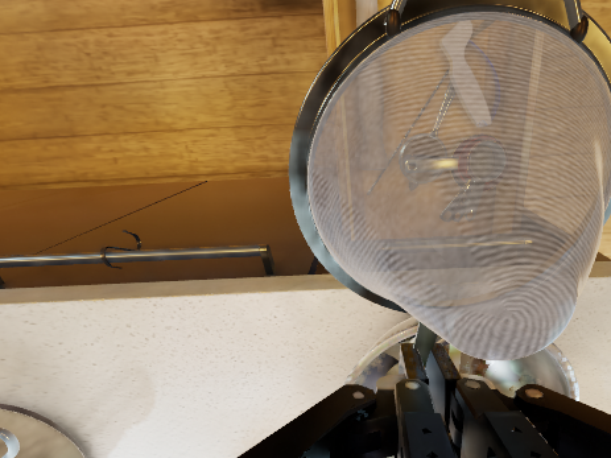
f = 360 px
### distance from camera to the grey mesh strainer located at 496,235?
53 mm

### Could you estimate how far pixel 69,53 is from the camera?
1256 mm

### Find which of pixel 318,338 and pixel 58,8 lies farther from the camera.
pixel 58,8

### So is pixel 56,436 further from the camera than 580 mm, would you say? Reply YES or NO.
NO

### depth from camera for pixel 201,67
1199 mm

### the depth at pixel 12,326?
396 mm

